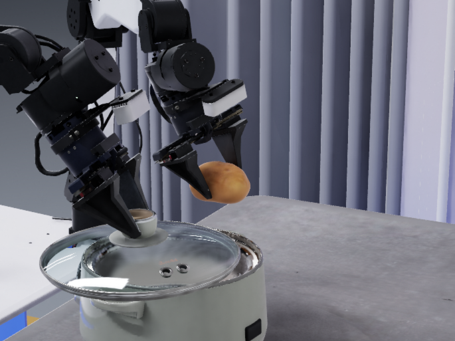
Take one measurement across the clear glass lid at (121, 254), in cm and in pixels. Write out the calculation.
Real size ≈ 23.5 cm
Edge pixels: (41, 254), (240, 254)
Apparent size = 240 - 41 = 199 px
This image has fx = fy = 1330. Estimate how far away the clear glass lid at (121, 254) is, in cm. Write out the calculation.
Depth = focal length · real size / apparent size = 1330 · 23.5 / 199 = 157.1 cm
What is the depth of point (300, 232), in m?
2.236
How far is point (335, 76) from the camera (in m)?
3.017
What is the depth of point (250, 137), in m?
3.203
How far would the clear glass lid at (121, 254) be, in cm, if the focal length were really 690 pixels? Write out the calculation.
Depth = focal length · real size / apparent size = 690 · 23.5 / 199 = 81.5 cm
